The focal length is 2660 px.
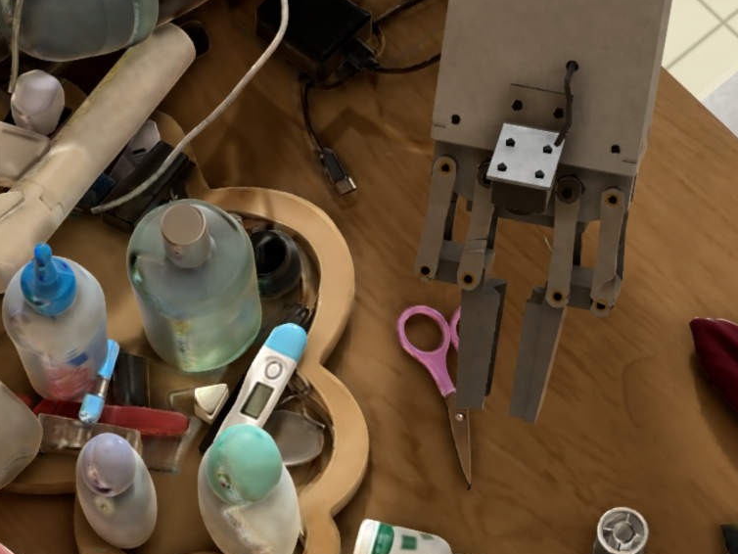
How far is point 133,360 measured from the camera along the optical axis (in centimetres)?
131.6

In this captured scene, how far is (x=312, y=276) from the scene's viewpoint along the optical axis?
134.3 cm

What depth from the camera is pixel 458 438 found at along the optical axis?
51.53 inches

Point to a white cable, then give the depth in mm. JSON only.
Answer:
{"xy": [194, 132], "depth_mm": 1313}

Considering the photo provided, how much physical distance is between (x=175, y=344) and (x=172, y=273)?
0.176 ft

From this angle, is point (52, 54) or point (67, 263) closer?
point (67, 263)

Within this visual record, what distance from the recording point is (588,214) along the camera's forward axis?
3.756 ft

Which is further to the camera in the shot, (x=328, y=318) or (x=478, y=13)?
(x=328, y=318)

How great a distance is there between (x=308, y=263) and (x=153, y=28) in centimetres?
14.2

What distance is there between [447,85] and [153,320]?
223mm

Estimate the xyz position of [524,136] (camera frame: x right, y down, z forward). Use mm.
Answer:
(65, -59, 1122)

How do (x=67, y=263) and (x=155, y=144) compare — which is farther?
(x=155, y=144)

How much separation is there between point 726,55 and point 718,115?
1.659 feet

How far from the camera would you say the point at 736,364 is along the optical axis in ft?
4.277

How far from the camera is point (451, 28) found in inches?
44.16

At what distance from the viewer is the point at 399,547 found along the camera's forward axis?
1.256 metres

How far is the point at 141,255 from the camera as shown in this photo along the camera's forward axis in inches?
49.31

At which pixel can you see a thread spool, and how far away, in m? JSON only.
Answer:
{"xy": [622, 526], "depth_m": 1.265}

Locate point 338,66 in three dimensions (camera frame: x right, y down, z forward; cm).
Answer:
(-1.6, -11.0, 139.1)
